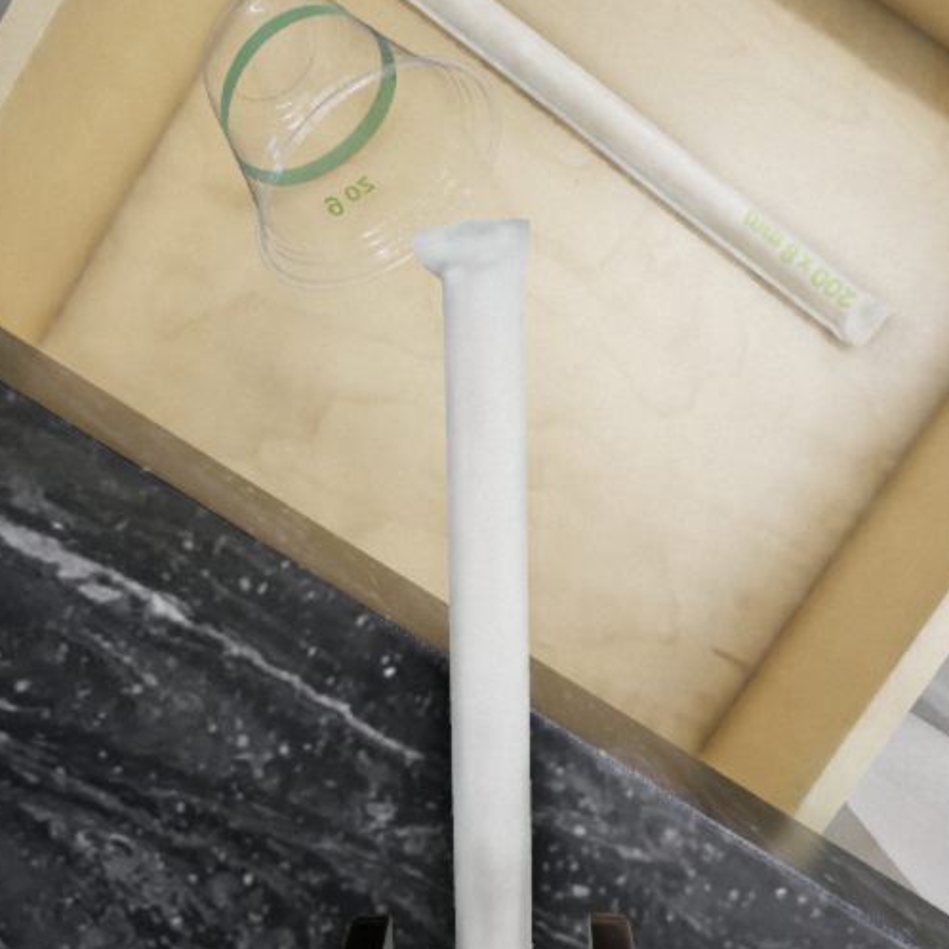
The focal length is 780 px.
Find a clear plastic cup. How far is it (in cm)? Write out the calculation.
Position in the image: (275, 86)
Endpoints: (235, 158), (485, 76)
Apparent size = sqrt((485 - 235)^2 + (158 - 76)^2) = 263 px
Real size ≈ 8.5 cm
Depth = focal length * real size / apparent size = 780 * 8.5 / 263 = 25.2 cm
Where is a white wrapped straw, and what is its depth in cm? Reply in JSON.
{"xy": [471, 252], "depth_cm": 16.1}
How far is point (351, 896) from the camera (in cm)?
17.9
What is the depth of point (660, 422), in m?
0.322
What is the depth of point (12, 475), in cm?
17.1
